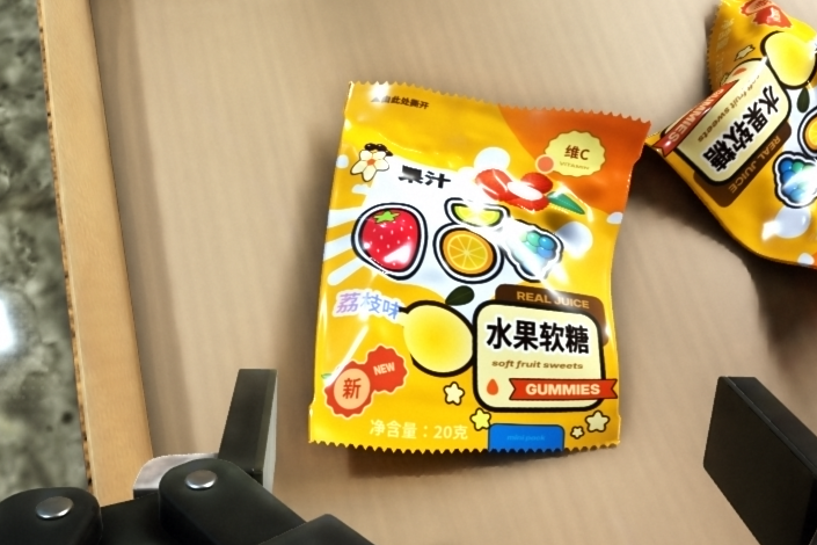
[request] To grasp the orange snack packet at [414, 252], what opening width is needed? Tell me briefly.
[reply] Width-wise, the orange snack packet at [414, 252] comes in at 0.082 m.
[request] Depth reading at the orange snack packet at [414, 252]? Tell me briefly.
[reply] The estimated depth of the orange snack packet at [414, 252] from the camera is 0.219 m.
